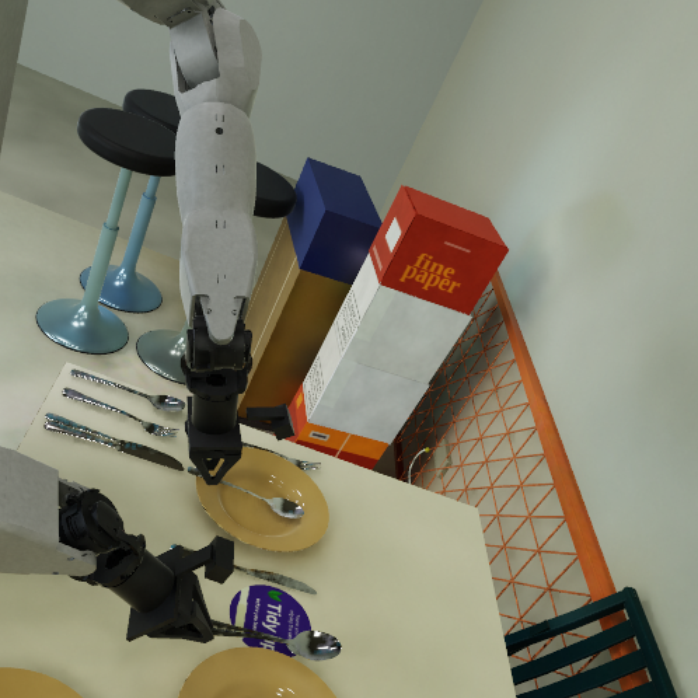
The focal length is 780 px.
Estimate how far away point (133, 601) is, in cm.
84.1
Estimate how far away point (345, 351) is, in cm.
225.4
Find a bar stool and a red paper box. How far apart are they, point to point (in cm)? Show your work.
Bar stool: pixel (146, 149), depth ≈ 226.0 cm
Red paper box: pixel (450, 259), depth ≈ 207.8 cm
Gap across the image ≈ 91.6 cm
Depth gap = 226.0 - 207.8 = 18.2 cm
Straight-line distance = sqrt(gap across the image^2 + depth gap^2) = sqrt(91.6^2 + 18.2^2) = 93.4 cm
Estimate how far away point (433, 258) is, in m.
2.072
